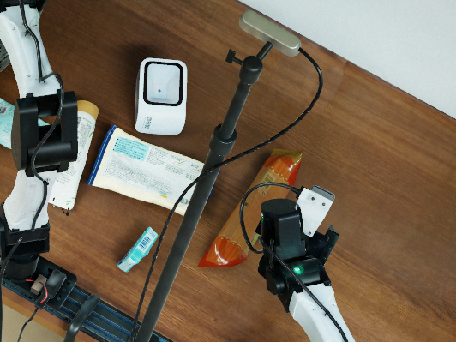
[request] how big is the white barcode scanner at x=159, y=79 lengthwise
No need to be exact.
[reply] 14 centimetres
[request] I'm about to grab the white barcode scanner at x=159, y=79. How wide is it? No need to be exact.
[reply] 9 centimetres
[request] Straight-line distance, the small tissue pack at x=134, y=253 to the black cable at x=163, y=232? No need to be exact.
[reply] 41 centimetres
